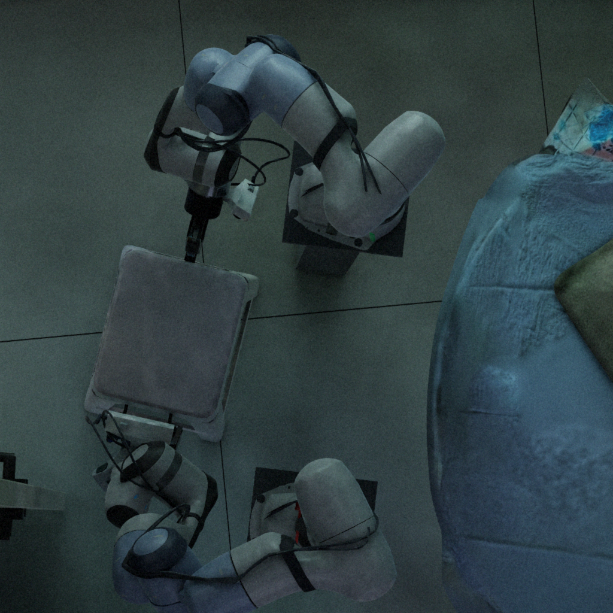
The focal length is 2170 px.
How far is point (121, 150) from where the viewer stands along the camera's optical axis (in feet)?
15.856

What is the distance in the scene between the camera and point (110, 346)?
437.0 centimetres

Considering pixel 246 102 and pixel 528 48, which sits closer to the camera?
pixel 246 102

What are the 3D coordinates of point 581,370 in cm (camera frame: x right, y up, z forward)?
(52.0, -12.2, 410.2)

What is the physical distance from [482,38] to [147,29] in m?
0.757

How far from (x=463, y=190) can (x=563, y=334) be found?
0.835m

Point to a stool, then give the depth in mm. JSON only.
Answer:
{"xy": [200, 313], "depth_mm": 4383}

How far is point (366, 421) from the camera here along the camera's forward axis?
4.806 meters

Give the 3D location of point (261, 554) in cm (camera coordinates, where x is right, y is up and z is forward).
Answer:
(-7.7, -42.1, 367.8)

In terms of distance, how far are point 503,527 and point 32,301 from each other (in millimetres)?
1286

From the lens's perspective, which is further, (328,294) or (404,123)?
(328,294)

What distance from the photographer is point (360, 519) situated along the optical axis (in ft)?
12.042

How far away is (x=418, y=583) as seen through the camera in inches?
188.13

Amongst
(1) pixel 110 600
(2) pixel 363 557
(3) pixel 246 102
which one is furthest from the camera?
(1) pixel 110 600

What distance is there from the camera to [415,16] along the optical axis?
4901 mm

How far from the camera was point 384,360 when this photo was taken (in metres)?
4.822

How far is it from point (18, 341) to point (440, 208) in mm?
985

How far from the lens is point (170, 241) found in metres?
4.820
